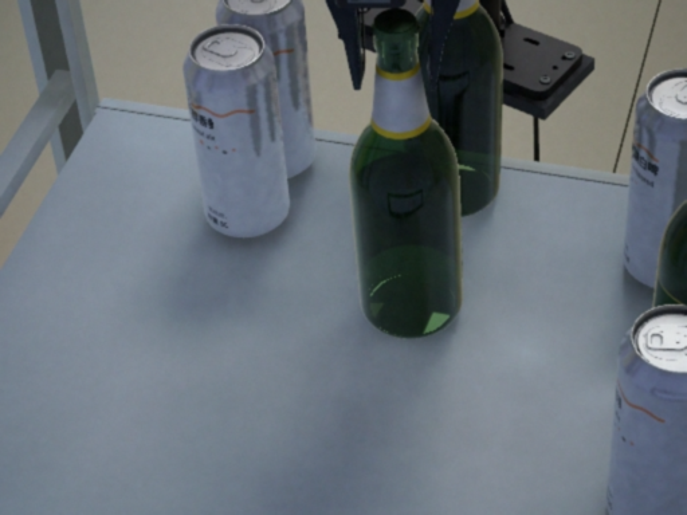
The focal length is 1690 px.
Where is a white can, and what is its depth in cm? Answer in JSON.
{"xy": [231, 95], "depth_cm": 119.6}
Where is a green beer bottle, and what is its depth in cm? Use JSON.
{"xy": [395, 191], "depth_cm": 111.4}
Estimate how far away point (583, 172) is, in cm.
133.9
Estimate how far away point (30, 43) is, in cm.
138.4
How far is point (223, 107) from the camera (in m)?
1.204
